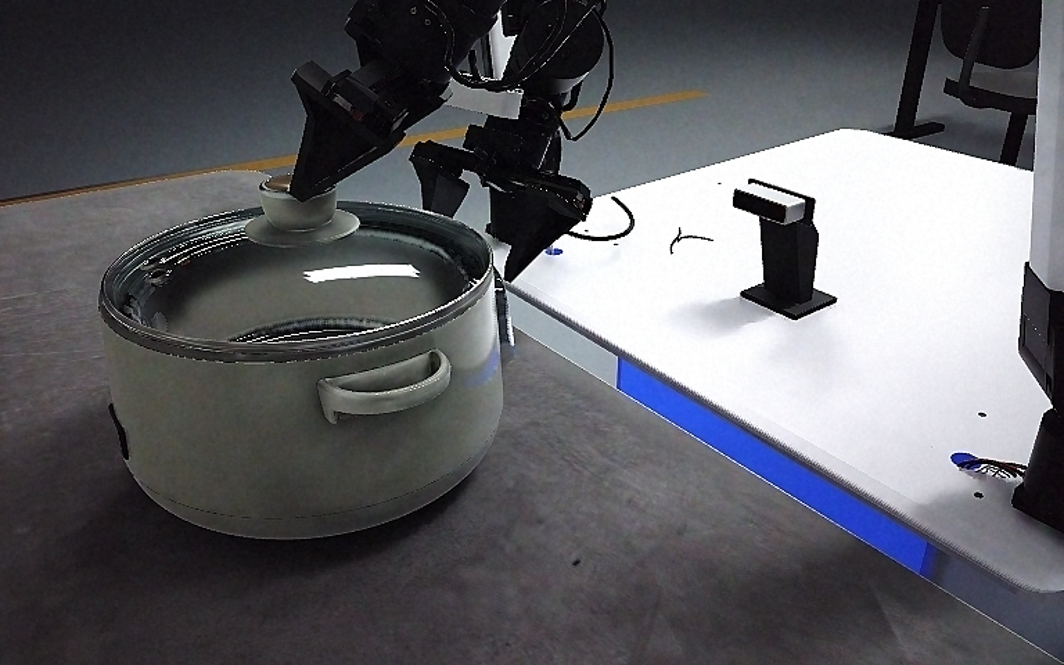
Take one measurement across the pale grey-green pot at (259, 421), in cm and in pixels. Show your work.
True size ≈ 23.1 cm
Opposite edges: (111, 419), (502, 396)
Size in the image = √((502 - 111)² + (419 - 396)²) = 392 px
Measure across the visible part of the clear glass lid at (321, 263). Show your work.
True size ≈ 23.3 cm
Opposite edges: (112, 263), (492, 263)
Size in the image = 492 - 112 = 380 px
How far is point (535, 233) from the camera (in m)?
0.736
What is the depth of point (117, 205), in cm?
108.6
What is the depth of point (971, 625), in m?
0.482
